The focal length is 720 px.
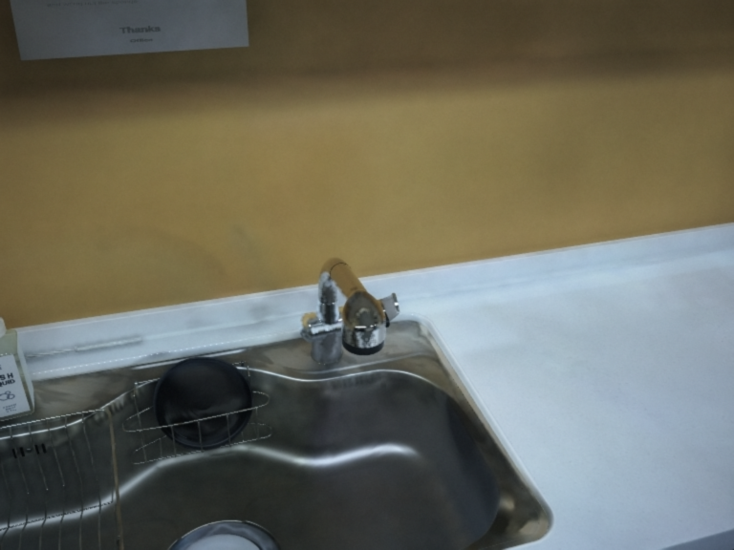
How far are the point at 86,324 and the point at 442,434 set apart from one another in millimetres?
609

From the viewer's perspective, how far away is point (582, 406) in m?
1.092

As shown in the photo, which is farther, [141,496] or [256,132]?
[141,496]

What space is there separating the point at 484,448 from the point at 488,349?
0.689ft

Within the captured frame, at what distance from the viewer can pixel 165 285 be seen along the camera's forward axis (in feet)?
3.932

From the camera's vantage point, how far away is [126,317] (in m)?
1.186

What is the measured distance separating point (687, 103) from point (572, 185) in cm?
25.6

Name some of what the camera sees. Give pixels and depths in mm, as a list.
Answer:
- sink faucet (329, 322): 1152 mm
- metal rack (48, 418): 1067 mm
- long white strip (123, 342): 1196 mm

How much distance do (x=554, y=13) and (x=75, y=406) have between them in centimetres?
97.2

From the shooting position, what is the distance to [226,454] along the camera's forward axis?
1.258 m

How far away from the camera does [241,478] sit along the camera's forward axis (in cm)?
121.9

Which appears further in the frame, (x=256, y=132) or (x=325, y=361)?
(x=325, y=361)

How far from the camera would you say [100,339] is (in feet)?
3.915

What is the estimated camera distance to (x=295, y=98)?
109.9 cm

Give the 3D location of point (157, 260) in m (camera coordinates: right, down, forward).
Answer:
(-0.341, -0.024, 1.170)

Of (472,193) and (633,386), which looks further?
(472,193)

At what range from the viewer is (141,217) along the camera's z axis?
1.124 meters

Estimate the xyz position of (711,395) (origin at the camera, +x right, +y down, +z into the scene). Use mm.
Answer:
(536, 188, 1118)
